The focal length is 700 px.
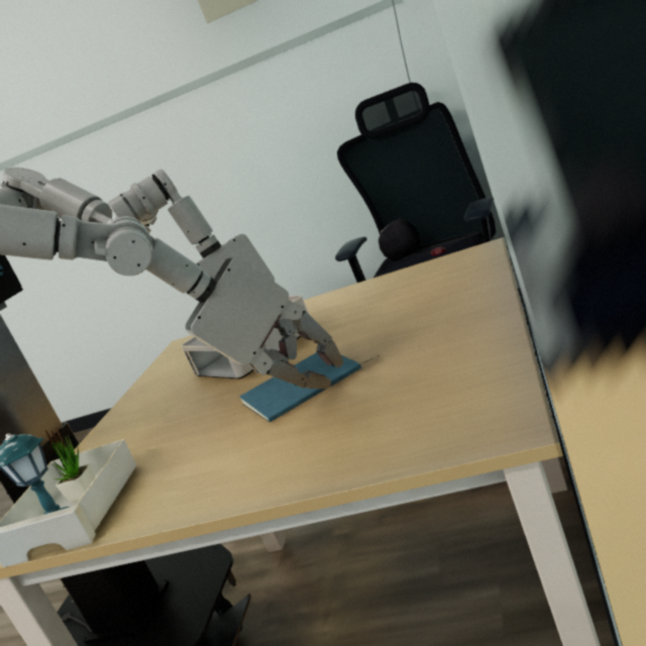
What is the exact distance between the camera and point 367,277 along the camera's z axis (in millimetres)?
3440

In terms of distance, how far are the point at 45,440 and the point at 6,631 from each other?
4.063ft

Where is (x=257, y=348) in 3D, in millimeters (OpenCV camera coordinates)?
(-114, 45, 1229)

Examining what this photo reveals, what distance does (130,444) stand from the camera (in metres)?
1.47

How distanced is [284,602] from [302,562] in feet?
0.53

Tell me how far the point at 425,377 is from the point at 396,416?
12.6 cm

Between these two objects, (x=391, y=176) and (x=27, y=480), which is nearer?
(x=27, y=480)

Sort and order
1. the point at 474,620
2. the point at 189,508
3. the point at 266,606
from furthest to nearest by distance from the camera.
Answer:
the point at 266,606 → the point at 474,620 → the point at 189,508

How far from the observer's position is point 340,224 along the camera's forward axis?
11.030ft

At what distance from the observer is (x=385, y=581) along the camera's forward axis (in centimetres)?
193.8

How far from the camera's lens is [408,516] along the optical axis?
85.47 inches

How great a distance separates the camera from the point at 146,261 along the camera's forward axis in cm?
103.7

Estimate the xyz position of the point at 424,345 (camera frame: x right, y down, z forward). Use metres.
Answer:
(0.199, 0.045, 1.371)

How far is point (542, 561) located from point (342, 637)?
0.96 metres

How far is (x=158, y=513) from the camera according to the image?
1.15 m

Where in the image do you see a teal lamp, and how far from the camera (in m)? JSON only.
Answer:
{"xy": [30, 456], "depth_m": 1.147}

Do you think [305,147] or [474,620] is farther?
[305,147]

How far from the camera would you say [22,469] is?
3.772 feet

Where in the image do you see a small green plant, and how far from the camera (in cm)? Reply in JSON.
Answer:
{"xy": [71, 490], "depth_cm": 127.4}
